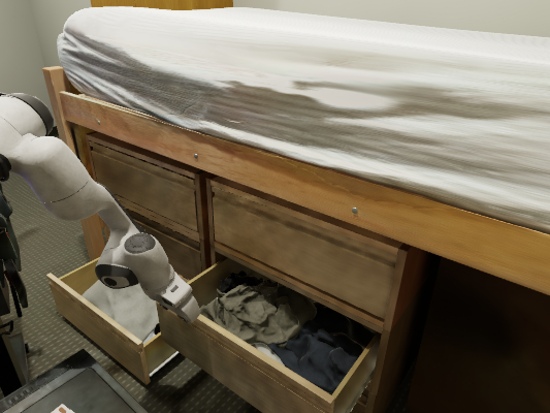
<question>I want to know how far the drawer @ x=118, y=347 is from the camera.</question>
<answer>1.458 m</answer>
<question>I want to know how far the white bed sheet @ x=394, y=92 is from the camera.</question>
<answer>0.744 m</answer>
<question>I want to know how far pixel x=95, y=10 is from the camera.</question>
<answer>1.304 m</answer>
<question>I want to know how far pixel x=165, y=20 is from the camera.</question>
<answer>1.166 m</answer>
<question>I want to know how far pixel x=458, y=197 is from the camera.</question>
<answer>0.715 m</answer>
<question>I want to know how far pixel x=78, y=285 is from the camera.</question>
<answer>1.765 m</answer>
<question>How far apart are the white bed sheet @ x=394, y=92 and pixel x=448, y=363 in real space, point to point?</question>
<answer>0.819 m</answer>
